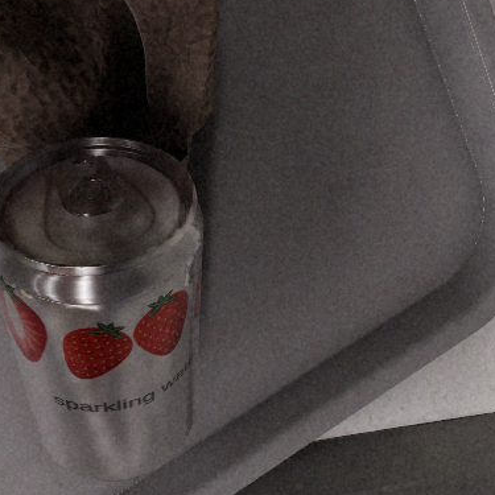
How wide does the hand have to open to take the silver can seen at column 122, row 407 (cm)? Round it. 5 centimeters or so.
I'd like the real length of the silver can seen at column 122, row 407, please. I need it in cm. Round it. I'd guess 11 centimeters.
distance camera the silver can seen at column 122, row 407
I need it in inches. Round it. It's about 7 inches away.
